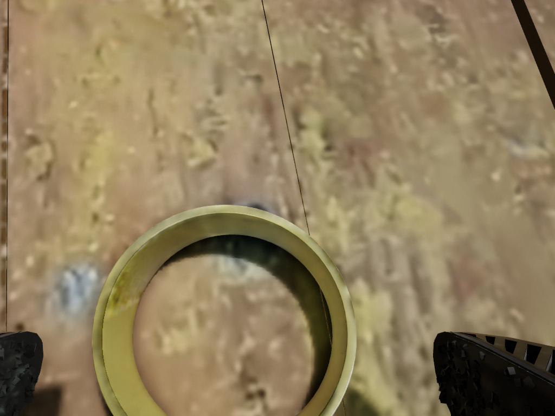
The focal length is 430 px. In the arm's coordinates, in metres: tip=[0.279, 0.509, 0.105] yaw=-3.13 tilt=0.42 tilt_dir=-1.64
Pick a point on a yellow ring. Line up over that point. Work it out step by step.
Yellow ring: pixel (161, 242)
Spot straight below the gripper: (247, 342)
Error right in the picture ≈ -0.020 m
Error up in the picture ≈ 0.022 m
Picture right, in the arm's axes = (cos(yaw), sin(yaw)) = (cos(-3.13), sin(-3.13)) = (-1.000, -0.012)
Picture up, in the arm's axes = (-sin(yaw), cos(yaw)) = (0.012, -1.000)
Move = error right × picture right + error up × picture up = -0.020 × (-1.000, -0.012) + 0.022 × (0.012, -1.000) = (0.020, -0.022) m
New position = tip + move = (0.279, 0.509) + (0.020, -0.022) = (0.299, 0.487) m
Distance to move = √(0.020² + (-0.022)²) = 0.030 m
Already lined up (within 0.02 m)? 0.030 ≥ 0.02, so no
